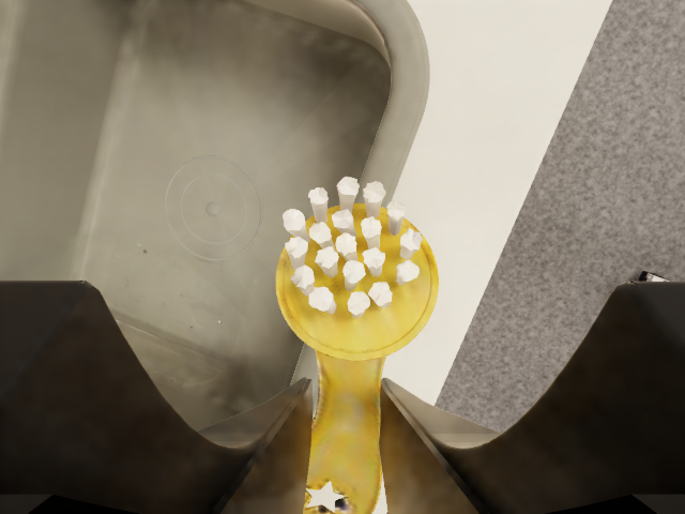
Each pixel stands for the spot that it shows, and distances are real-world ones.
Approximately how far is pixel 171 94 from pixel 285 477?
23.5cm

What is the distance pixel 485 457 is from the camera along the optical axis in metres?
0.046

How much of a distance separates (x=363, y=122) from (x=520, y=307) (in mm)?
660

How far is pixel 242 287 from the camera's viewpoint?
0.279m

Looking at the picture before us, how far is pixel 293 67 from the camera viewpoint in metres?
0.251

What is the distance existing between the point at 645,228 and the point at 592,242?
0.079 metres

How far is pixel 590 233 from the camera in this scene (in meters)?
0.780

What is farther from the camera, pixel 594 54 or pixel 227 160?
pixel 594 54

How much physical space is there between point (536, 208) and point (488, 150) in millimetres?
661

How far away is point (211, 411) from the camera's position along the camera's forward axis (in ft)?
0.930

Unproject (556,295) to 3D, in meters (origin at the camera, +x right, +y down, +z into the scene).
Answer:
(0.353, 0.063, 0.808)

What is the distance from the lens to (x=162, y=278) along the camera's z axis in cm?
28.7

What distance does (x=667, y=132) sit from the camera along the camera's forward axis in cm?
73.4

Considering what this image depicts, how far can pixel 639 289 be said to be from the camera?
2.3 centimetres

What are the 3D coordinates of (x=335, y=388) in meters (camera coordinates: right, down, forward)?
(-0.002, 0.033, 0.122)

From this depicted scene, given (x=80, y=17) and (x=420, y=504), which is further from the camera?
(x=80, y=17)

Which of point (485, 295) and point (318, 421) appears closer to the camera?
point (318, 421)

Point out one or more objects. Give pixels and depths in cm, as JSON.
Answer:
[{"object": "yellow brush", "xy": [333, 274], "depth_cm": 12.1}]
